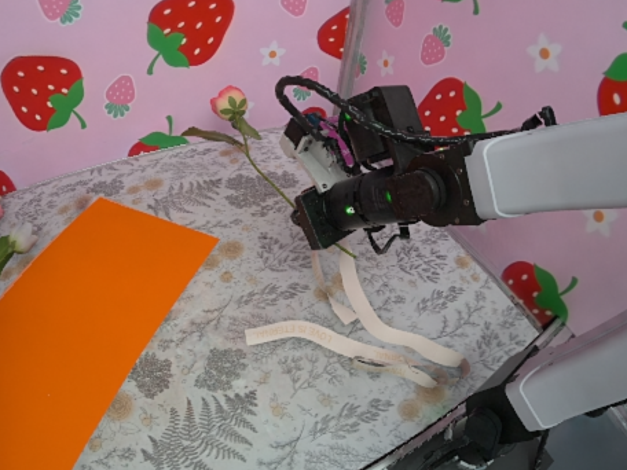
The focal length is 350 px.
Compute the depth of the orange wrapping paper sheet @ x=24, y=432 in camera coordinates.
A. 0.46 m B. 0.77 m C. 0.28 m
C. 0.28 m
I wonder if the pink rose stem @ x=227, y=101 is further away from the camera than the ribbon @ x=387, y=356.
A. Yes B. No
A. Yes
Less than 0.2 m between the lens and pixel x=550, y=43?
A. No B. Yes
A. No
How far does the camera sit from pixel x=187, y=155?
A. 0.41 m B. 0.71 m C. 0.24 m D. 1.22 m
B. 0.71 m
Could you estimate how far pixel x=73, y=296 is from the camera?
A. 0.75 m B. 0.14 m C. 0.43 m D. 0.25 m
C. 0.43 m
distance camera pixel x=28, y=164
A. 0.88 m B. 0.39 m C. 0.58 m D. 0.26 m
C. 0.58 m
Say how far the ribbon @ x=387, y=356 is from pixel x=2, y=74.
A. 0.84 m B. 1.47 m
A. 0.84 m
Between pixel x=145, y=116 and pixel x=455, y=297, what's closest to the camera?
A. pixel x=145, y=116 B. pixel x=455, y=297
B. pixel x=455, y=297
